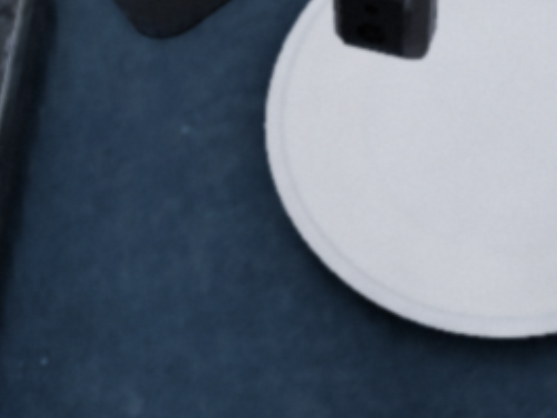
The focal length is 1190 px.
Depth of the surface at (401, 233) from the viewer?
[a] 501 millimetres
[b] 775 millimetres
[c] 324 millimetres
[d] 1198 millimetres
[a]
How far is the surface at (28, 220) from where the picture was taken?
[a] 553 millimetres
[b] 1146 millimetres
[a]
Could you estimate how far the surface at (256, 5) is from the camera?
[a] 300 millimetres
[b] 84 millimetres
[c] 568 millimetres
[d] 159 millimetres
[c]
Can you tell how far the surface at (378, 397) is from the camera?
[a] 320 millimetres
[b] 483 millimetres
[b]
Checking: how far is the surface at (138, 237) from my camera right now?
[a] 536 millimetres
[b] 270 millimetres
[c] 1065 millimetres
[a]
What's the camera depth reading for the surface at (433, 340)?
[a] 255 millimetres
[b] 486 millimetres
[b]
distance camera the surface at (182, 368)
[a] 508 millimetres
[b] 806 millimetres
[a]
